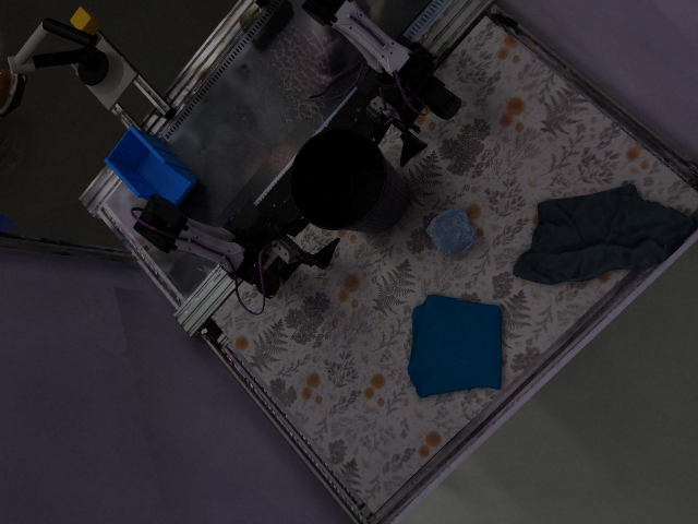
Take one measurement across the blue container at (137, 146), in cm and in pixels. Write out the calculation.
Actual size ≈ 24.8 cm
Opposite edges: (121, 139), (182, 200)
Size in pixels = sqrt((182 - 121)^2 + (200 - 139)^2) = 86 px
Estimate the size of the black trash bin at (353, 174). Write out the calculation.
Actual size ≈ 23.3 cm
Opposite edges: (304, 218), (384, 157)
Size in pixels = sqrt((384 - 304)^2 + (218 - 157)^2) = 101 px
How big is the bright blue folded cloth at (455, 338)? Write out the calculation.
Actual size ≈ 22.8 cm
Opposite edges: (453, 391), (457, 299)
Size in pixels = sqrt((457 - 453)^2 + (391 - 299)^2) = 92 px
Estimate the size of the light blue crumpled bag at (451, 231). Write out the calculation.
Actual size ≈ 11.2 cm
Opposite edges: (443, 211), (460, 254)
Size in pixels = sqrt((460 - 443)^2 + (254 - 211)^2) = 46 px
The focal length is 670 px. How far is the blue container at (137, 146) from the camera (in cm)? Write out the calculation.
Distance = focal length * actual size / size in pixels = 670 * 24.8 / 86 = 193.2 cm
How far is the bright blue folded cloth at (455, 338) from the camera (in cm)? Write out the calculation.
Distance = focal length * actual size / size in pixels = 670 * 22.8 / 92 = 166.0 cm
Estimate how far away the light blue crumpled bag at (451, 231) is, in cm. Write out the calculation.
Distance = focal length * actual size / size in pixels = 670 * 11.2 / 46 = 163.1 cm
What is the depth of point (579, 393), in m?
2.27
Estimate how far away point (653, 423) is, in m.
2.19
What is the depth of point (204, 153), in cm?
196.8
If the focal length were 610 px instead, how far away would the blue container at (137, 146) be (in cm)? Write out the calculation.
Distance = focal length * actual size / size in pixels = 610 * 24.8 / 86 = 175.9 cm
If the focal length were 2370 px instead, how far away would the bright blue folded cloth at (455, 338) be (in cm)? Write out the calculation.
Distance = focal length * actual size / size in pixels = 2370 * 22.8 / 92 = 587.3 cm
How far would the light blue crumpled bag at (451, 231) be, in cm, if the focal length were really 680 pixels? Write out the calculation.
Distance = focal length * actual size / size in pixels = 680 * 11.2 / 46 = 165.6 cm
